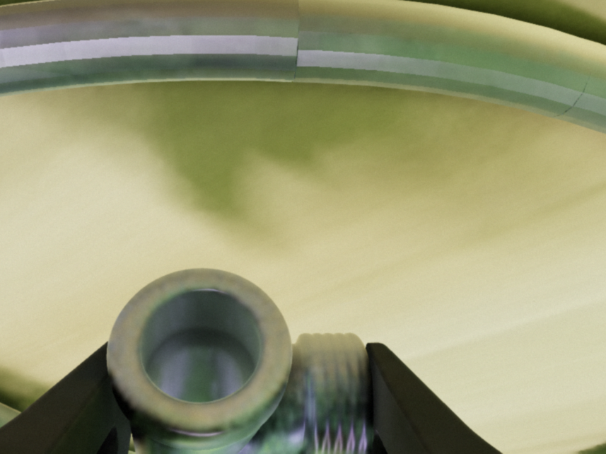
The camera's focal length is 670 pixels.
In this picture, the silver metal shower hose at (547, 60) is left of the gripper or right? right
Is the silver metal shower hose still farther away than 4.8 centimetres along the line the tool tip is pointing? no
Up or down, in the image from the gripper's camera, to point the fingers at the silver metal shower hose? up
